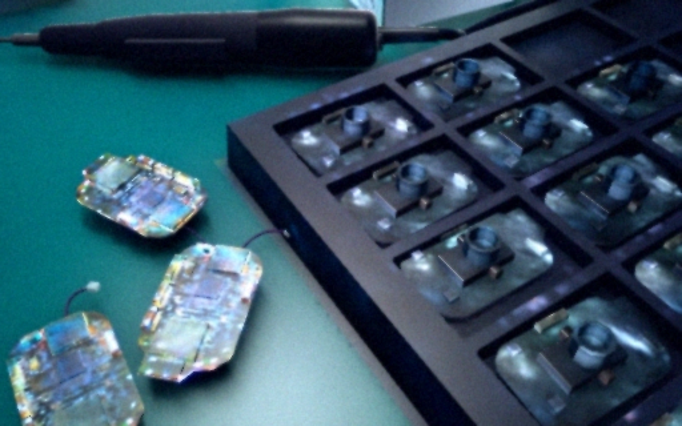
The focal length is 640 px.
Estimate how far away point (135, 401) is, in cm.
23.1
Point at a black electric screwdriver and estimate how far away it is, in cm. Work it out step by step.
Location: (172, 35)
Edge pixels: (219, 12), (219, 66)
Apparent size = 66 - 12 = 54 px
True size ≈ 3.2 cm
Depth = focal length * true size / apparent size = 640 * 3.2 / 54 = 37.9 cm
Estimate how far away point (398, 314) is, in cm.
24.0
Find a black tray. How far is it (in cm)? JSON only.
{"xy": [606, 35], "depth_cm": 39.3}
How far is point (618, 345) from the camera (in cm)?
23.0
